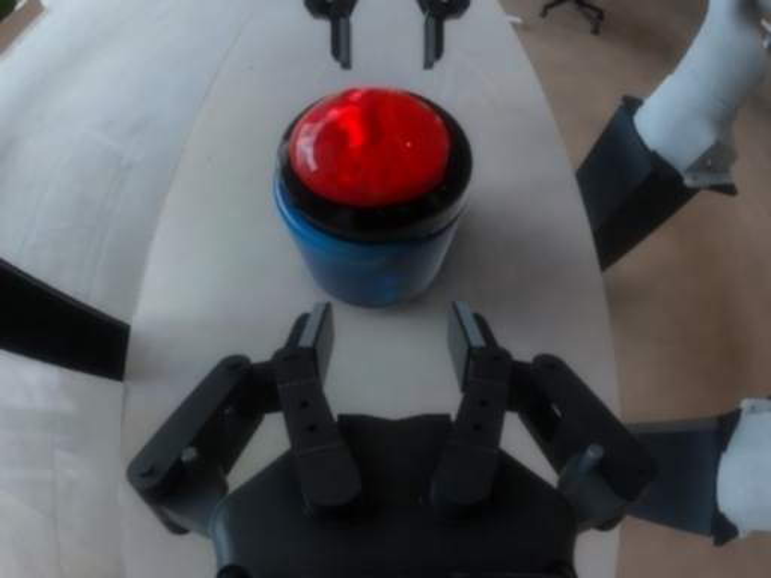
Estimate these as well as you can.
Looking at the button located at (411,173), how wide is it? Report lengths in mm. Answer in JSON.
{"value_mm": 97}
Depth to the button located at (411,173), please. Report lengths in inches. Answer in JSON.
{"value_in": 5.9}
